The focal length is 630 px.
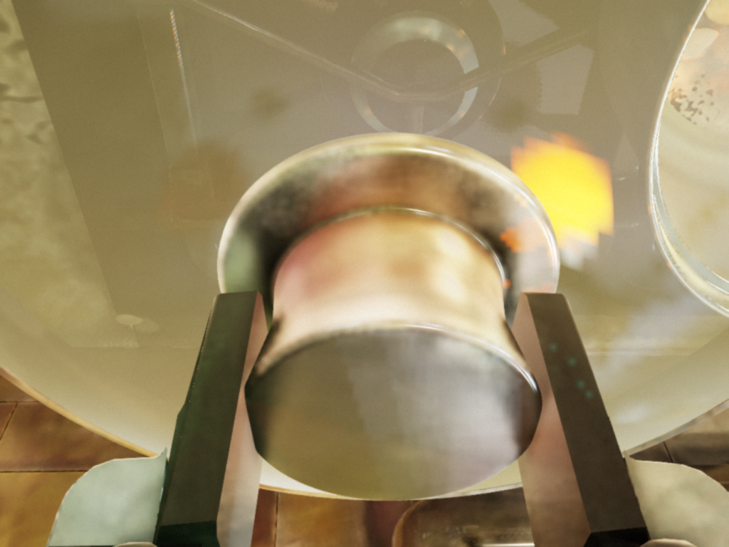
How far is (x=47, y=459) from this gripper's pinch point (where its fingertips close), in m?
0.341

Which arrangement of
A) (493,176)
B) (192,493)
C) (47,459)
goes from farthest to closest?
1. (47,459)
2. (493,176)
3. (192,493)

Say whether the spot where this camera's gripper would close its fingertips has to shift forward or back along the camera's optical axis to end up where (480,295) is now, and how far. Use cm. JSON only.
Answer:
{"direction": "back", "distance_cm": 1.7}

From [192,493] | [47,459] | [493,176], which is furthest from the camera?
[47,459]

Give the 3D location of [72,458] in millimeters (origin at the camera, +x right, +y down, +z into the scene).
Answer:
(-170, 107, 368)

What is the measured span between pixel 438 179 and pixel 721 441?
38.2 centimetres

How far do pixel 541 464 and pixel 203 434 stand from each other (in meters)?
0.043

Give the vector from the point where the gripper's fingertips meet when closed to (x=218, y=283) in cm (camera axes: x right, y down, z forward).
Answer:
(-2.8, -0.7, 0.4)

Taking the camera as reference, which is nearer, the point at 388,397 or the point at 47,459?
the point at 388,397

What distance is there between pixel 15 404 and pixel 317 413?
0.384 metres

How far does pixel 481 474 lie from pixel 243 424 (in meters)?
0.036

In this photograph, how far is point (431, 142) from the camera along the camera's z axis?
0.087m

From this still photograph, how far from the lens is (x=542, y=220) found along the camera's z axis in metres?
0.094

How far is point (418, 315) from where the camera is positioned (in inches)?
2.86

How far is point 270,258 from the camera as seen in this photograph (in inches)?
3.84

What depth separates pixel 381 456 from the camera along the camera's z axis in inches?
3.50

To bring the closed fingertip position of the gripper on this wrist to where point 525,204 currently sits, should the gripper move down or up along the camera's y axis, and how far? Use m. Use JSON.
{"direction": "up", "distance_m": 0.019}

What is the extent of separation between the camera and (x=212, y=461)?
0.071m

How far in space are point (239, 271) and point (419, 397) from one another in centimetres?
3.7

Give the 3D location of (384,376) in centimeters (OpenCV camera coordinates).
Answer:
(0.2, 1.3, 7.7)

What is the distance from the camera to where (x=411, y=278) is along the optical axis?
0.079 meters

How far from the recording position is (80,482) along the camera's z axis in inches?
2.83

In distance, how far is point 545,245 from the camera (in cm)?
9.7

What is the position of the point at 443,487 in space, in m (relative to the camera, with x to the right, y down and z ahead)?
(0.012, 0.032, 0.095)

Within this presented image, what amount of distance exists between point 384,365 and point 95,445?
1.152ft

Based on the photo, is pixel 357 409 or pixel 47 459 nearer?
pixel 357 409

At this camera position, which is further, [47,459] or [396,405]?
[47,459]
